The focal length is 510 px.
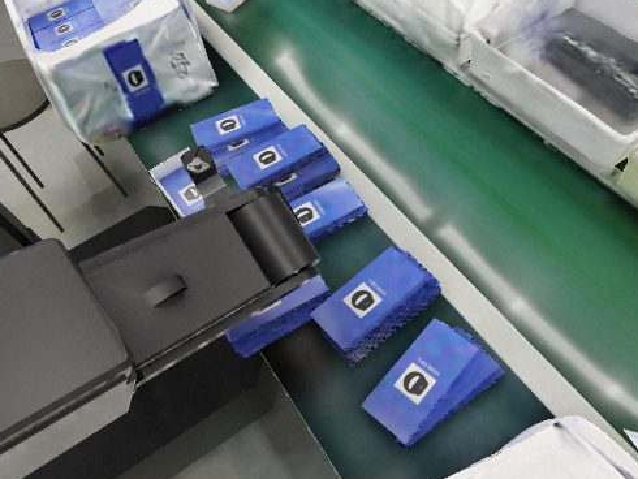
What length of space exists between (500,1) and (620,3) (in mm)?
190

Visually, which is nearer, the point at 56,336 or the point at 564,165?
the point at 56,336

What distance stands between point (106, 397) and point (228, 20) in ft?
3.08

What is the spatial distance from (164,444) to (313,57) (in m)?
0.83

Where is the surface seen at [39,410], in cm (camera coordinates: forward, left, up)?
(21.5, 12.0, -7.4)

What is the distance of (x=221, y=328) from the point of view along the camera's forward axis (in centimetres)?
31.3

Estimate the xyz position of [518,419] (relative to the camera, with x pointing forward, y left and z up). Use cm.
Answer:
(57.0, -22.0, -19.9)

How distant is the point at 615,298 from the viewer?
635 mm

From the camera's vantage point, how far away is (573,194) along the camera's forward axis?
72.1 cm

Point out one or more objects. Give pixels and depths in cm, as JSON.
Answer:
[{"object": "plastic bin", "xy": [422, 30], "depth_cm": 89.5}]

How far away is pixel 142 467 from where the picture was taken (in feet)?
3.50

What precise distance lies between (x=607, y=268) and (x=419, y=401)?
1.000 feet

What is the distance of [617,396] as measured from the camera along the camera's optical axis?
575 mm

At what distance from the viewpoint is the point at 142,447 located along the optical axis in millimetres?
1050

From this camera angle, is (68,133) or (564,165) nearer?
(564,165)

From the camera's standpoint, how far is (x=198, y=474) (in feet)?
4.09

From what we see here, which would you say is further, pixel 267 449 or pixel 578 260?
pixel 267 449

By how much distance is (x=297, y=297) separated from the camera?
649 mm
